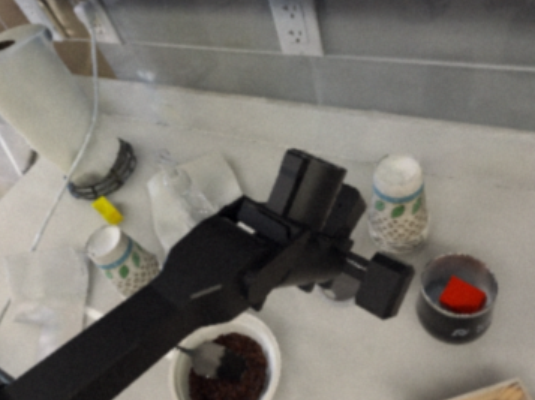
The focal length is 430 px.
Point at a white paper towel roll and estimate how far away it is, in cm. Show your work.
Location: (50, 111)
Endpoints: (9, 124), (68, 69)
Size in the image = √((68 − 9)² + (124 − 69)²) = 81 px
Real size ≈ 14.6 cm
Depth = focal length × real size ÷ size in the image = 430 × 14.6 ÷ 81 = 77.5 cm
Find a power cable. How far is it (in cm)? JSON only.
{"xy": [84, 17], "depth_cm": 80.2}
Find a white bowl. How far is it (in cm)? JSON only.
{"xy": [270, 343], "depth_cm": 56.6}
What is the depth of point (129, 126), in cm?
105.0
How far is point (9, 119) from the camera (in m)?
0.75
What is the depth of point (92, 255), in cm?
64.6
